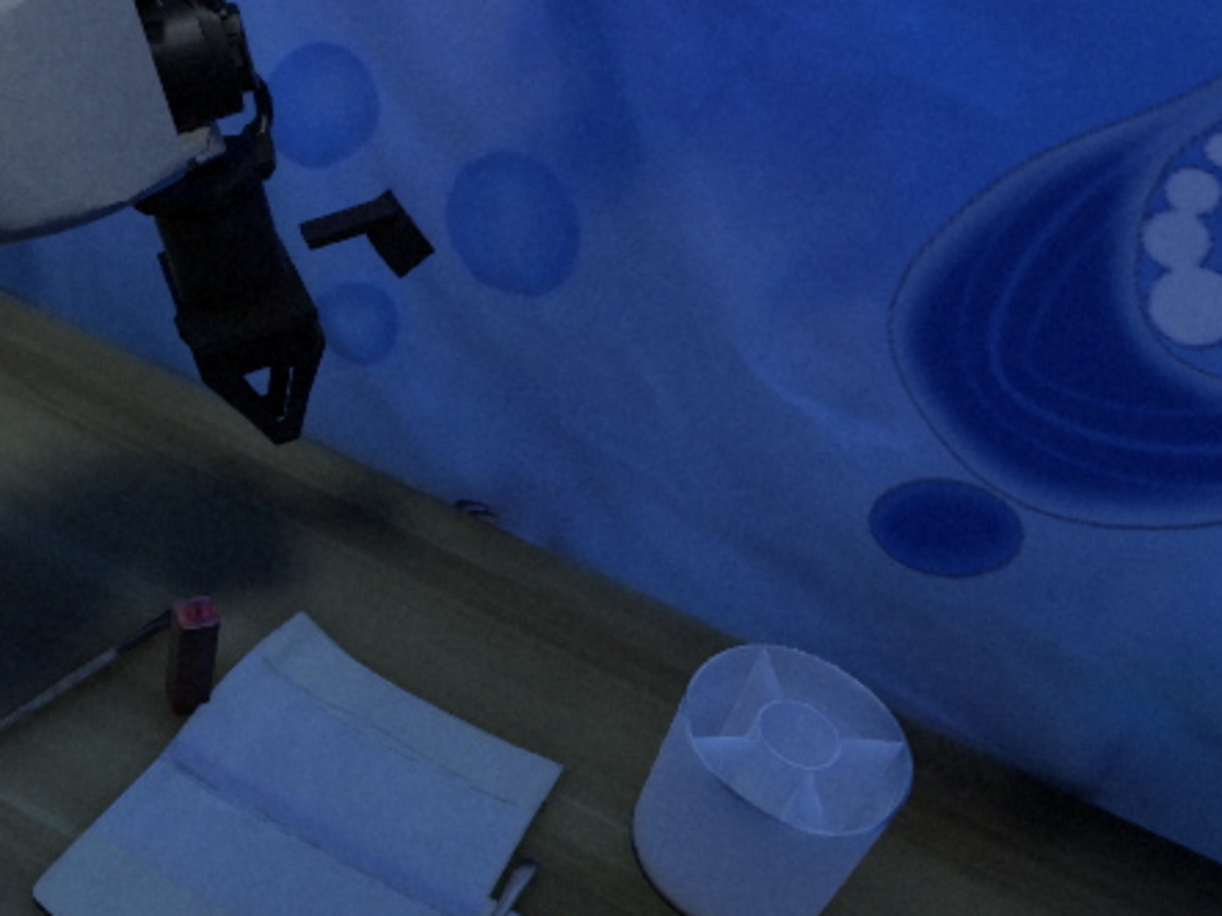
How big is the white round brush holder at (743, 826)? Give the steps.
Physical span: about 15.9 cm
Edge pixels: (671, 910), (848, 673)
Span in pixels = sqrt((848 - 671)^2 + (910 - 673)^2) = 296 px
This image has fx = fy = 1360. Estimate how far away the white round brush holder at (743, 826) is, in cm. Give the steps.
Depth = focal length * physical span / span in pixels = 1360 * 15.9 / 296 = 73.1 cm
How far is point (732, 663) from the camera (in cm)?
74.1
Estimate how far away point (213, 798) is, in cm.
72.3
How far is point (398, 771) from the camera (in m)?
0.759
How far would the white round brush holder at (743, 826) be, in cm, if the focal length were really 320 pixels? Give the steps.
Depth = focal length * physical span / span in pixels = 320 * 15.9 / 296 = 17.2 cm
